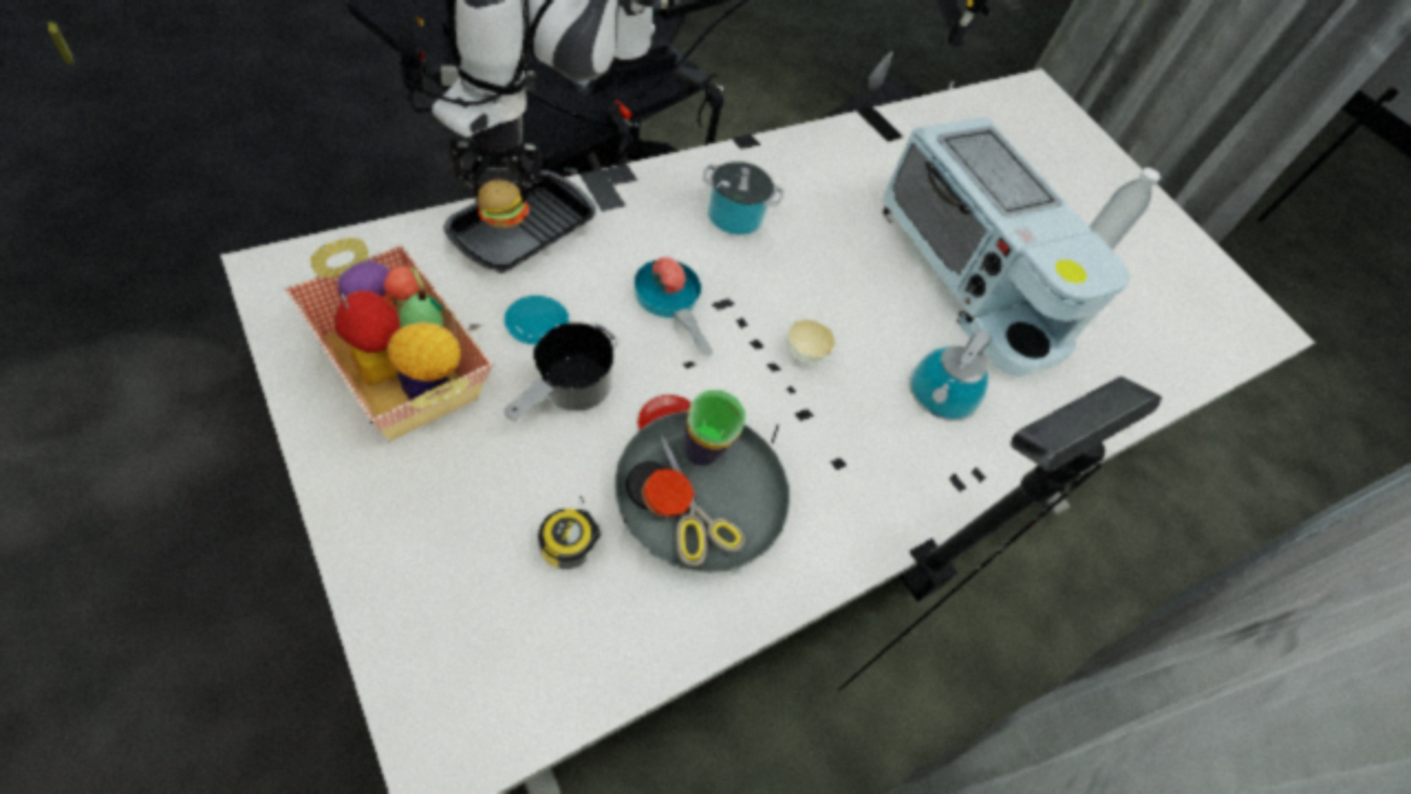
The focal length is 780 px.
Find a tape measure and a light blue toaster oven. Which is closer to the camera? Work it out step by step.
Tape measure: pixel (576, 534), depth ≈ 101.3 cm
Light blue toaster oven: pixel (951, 195), depth ≈ 132.2 cm
Depths: 101.3 < 132.2
Closer to the camera: tape measure
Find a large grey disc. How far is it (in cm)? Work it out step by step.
Location: (759, 514)
Edge pixels: (615, 472), (786, 515)
Size in the image = √((786 - 615)² + (515 - 472)²) = 176 px
Physical size ≈ 24.9 cm
Distance from the camera = focal length × physical size / size in the image = 780 × 24.9 / 176 = 110.4 cm
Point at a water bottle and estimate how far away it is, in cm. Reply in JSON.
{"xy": [1118, 223], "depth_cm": 139.8}
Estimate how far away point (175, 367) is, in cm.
192.3
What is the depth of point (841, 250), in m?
1.464
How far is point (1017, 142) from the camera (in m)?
1.764
